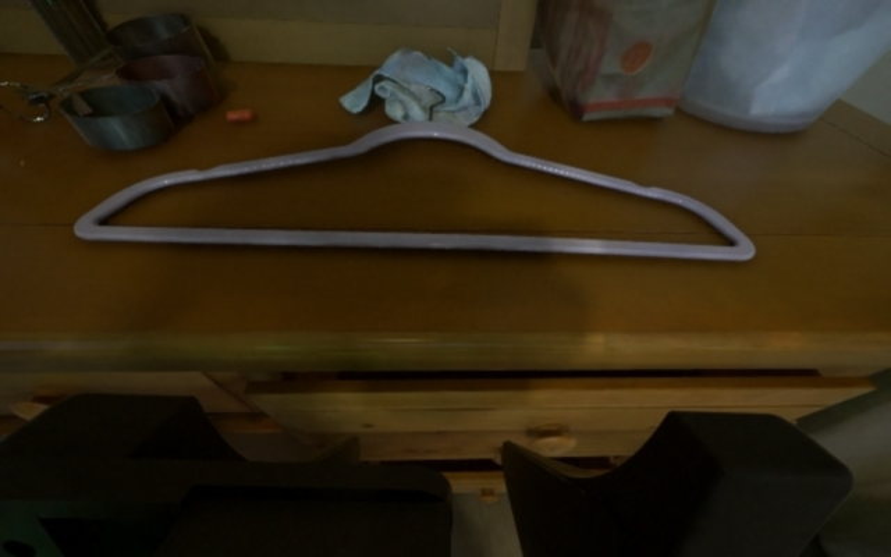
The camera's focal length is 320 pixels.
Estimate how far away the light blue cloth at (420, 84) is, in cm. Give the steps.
Actual size ~ 13.3 cm
Edges: (364, 80), (491, 89)
Apparent size = sqrt((491 - 364)**2 + (89 - 80)**2) = 127 px
Distance from the camera = focal length * actual size / apparent size = 320 * 13.3 / 127 = 33.5 cm
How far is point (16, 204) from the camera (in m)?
0.217
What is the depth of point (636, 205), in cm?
24.3
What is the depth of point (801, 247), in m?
0.220
